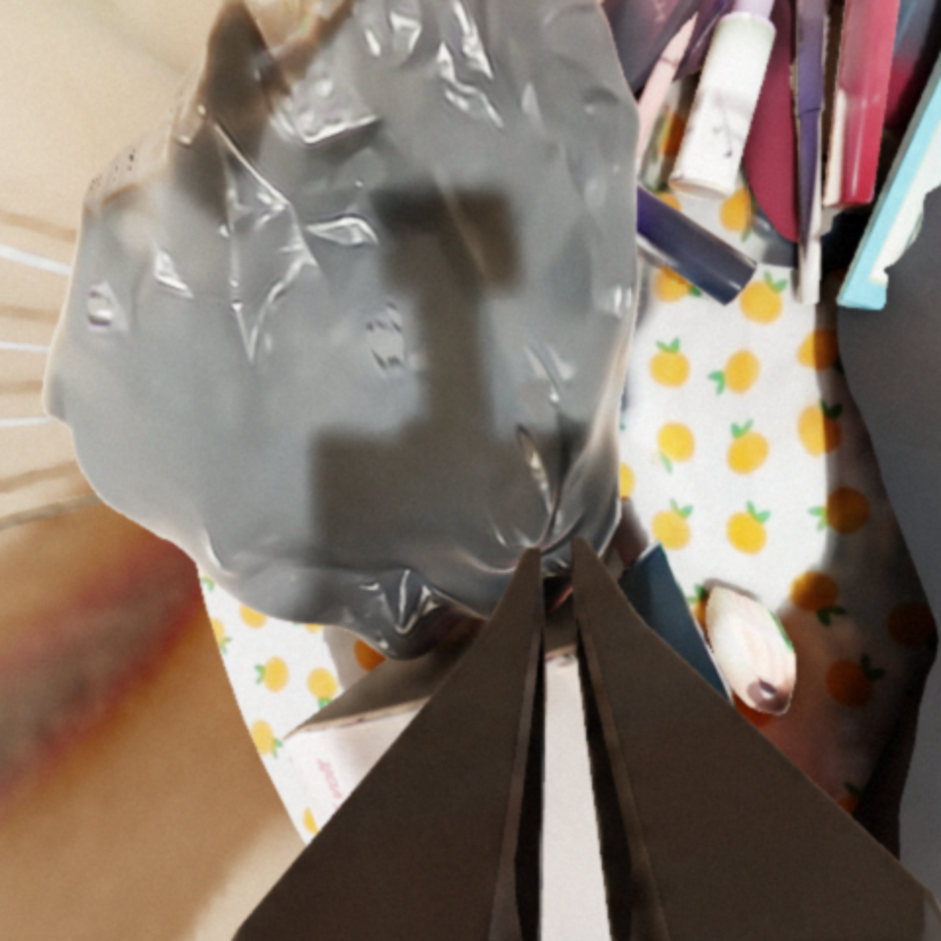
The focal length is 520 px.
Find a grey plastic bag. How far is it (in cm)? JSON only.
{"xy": [332, 346], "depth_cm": 20.0}
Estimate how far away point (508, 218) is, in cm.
17.3
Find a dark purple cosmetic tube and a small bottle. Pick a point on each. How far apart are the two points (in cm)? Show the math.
Dark purple cosmetic tube: pixel (728, 275), depth ≈ 20.4 cm
Small bottle: pixel (743, 61), depth ≈ 19.4 cm
Difference across the image ≈ 7.7 cm
Depth difference = 20.4 − 19.4 = 1.0 cm
Distance = √(difference across the image² + depth difference²) = √(7.7² + 1.0²) = 7.8 cm
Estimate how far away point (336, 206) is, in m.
0.198
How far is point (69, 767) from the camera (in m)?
0.779
